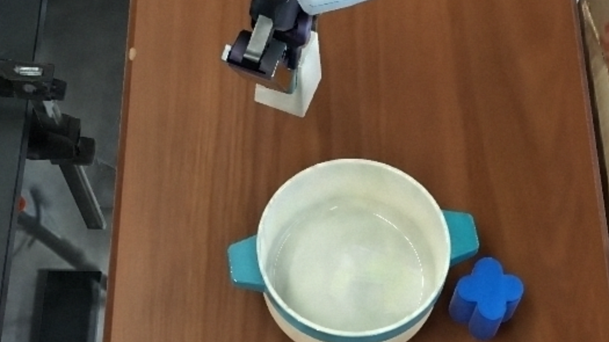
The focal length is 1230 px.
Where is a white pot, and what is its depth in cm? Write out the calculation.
Position in the image: (338, 240)
Edge pixels: (285, 333), (415, 180)
Size in the image = √((415 − 285)² + (333 − 180)²) = 201 px
True size ≈ 13.2 cm
Depth = focal length × true size / size in the image = 1230 × 13.2 / 201 = 80.8 cm
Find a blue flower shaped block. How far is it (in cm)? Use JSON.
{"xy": [490, 297], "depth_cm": 79.1}
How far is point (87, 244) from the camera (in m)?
1.663
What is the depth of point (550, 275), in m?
0.842
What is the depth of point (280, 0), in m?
0.671
